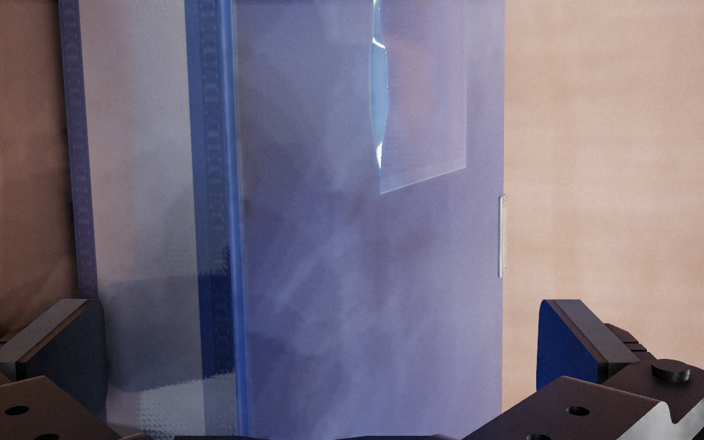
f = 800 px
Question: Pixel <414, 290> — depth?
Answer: Around 9.4 inches.

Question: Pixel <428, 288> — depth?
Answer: Around 9.9 inches.

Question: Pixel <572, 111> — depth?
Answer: Around 18.3 inches.

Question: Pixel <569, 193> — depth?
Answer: Around 18.8 inches.

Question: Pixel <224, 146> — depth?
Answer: Around 5.6 inches.

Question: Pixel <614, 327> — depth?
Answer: Around 5.8 inches.

